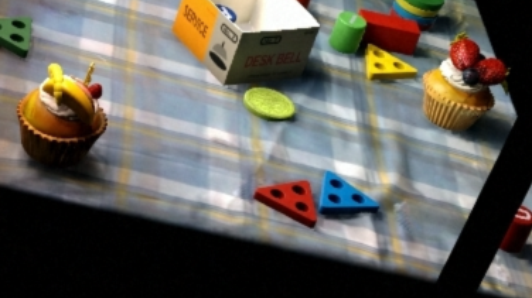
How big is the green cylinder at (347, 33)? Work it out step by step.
Real span ≈ 3.8 cm
Endpoints: (340, 52), (355, 14)
Span in the image = √((355 - 340)² + (52 - 14)²) = 41 px
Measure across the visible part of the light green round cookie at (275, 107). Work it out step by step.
Real span ≈ 4.5 cm
Endpoints: (245, 93), (292, 116)
Span in the image = √((292 - 245)² + (116 - 93)²) = 52 px
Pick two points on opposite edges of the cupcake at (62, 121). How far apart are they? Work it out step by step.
Real span ≈ 7.9 cm
Endpoints: (54, 63), (69, 166)
Span in the image = √((69 - 54)² + (166 - 63)²) = 104 px
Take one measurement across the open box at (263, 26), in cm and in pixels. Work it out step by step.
Real span ≈ 12.4 cm
Endpoints: (175, 34), (316, 22)
Span in the image = √((316 - 175)² + (34 - 22)²) = 142 px
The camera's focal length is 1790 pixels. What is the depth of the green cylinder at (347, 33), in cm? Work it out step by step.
Depth = focal length × real span / span in the image = 1790 × 3.8 / 41 = 165.9 cm
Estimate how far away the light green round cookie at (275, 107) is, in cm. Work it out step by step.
Depth = focal length × real span / span in the image = 1790 × 4.5 / 52 = 154.9 cm
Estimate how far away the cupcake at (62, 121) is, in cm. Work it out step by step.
Depth = focal length × real span / span in the image = 1790 × 7.9 / 104 = 136.0 cm
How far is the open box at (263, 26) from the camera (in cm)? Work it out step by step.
Depth = focal length × real span / span in the image = 1790 × 12.4 / 142 = 156.3 cm
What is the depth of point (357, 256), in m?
1.382
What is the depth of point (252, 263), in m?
1.362
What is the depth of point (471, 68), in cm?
157.2
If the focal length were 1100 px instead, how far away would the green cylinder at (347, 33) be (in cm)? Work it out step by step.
Depth = focal length × real span / span in the image = 1100 × 3.8 / 41 = 102.0 cm
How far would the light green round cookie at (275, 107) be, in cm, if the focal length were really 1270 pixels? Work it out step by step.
Depth = focal length × real span / span in the image = 1270 × 4.5 / 52 = 109.9 cm
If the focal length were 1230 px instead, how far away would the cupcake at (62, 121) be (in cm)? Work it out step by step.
Depth = focal length × real span / span in the image = 1230 × 7.9 / 104 = 93.4 cm
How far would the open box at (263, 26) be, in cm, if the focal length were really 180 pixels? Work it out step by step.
Depth = focal length × real span / span in the image = 180 × 12.4 / 142 = 15.7 cm
